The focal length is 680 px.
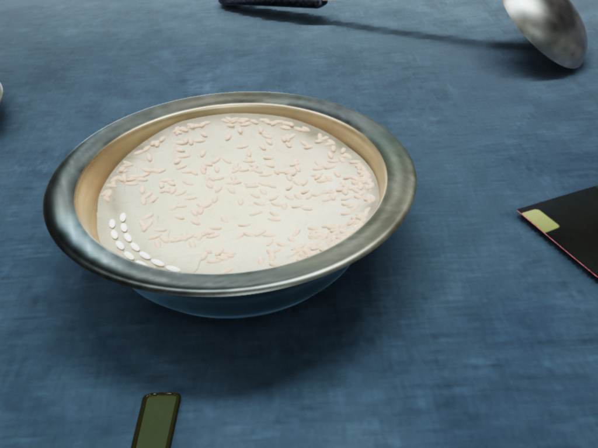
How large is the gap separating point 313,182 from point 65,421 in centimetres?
12.7

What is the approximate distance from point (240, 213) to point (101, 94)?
7.22 inches

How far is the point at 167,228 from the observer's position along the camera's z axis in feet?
0.828

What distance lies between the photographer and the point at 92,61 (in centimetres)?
43.8

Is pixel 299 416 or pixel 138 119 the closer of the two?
pixel 299 416

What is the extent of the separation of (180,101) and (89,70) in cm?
15.4

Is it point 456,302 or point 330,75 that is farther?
point 330,75

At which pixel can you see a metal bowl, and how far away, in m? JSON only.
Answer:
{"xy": [278, 292], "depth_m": 0.224}

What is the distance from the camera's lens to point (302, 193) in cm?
26.6

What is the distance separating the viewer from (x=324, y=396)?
215mm

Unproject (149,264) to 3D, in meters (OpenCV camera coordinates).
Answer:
(-0.052, 0.014, 0.235)

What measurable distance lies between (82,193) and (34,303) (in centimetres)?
4.5

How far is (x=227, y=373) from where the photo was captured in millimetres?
224

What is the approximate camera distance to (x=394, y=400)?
0.213 metres

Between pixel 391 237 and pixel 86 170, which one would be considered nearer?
pixel 86 170

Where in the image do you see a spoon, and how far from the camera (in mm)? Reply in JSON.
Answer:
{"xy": [157, 431], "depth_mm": 202}

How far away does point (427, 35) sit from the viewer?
45.9 cm

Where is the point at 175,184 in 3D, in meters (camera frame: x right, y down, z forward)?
(-0.050, -0.016, 0.275)

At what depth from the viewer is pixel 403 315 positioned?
0.244 meters
